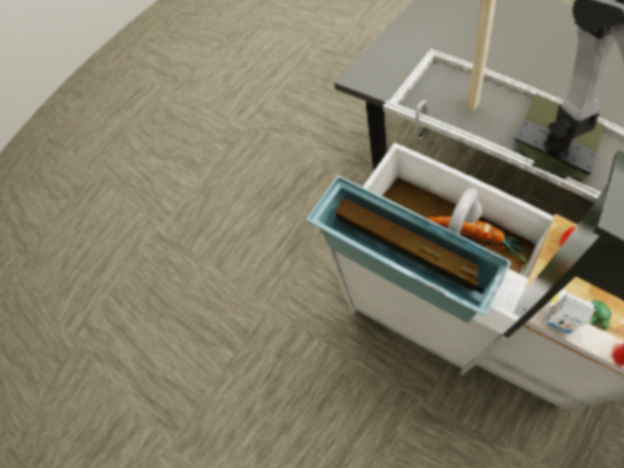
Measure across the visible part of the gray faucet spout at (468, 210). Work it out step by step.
True span: about 7.0 cm
Edges: (457, 233), (477, 193)
Span in pixels = sqrt((477 - 457)^2 + (233 - 193)^2) = 45 px
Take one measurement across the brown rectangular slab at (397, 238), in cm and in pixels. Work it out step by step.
True span: about 25.4 cm
Edges: (336, 208), (477, 279)
Span in pixels = sqrt((477 - 336)^2 + (279 - 208)^2) = 158 px
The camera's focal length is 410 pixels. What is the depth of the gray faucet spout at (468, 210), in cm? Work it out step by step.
Depth = focal length * true span / span in pixels = 410 * 7.0 / 45 = 63.8 cm
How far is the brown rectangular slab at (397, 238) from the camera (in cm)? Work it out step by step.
Depth = focal length * true span / span in pixels = 410 * 25.4 / 158 = 65.9 cm
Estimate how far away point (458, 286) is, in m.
0.648
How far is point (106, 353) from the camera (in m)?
1.307
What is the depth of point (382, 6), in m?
2.156
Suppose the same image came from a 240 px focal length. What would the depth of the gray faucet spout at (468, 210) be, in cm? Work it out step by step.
Depth = focal length * true span / span in pixels = 240 * 7.0 / 45 = 37.3 cm
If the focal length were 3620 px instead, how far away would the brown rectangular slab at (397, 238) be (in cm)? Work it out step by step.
Depth = focal length * true span / span in pixels = 3620 * 25.4 / 158 = 581.9 cm
